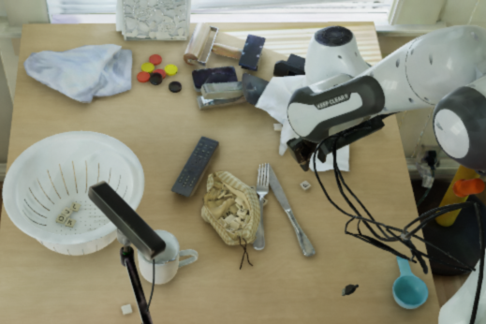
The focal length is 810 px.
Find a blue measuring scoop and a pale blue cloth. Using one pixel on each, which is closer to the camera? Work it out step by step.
Blue measuring scoop: pixel (413, 295), depth ≈ 166.5 cm
Pale blue cloth: pixel (113, 68), depth ≈ 196.7 cm
Comparison: 166.5 < 196.7
Closer: blue measuring scoop
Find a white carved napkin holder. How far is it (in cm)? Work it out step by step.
Position in the image: (164, 32)
Opposite edges: (122, 20), (187, 20)
Size in the image = 187 - 122 = 65 px
Actual size ≈ 15.7 cm
Depth = focal length * actual size / size in the image = 810 * 15.7 / 65 = 195.6 cm
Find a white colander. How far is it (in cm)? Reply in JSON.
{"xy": [131, 190], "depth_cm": 165.4}
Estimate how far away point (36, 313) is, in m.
1.612
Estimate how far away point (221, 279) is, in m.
1.671
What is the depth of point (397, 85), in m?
1.208
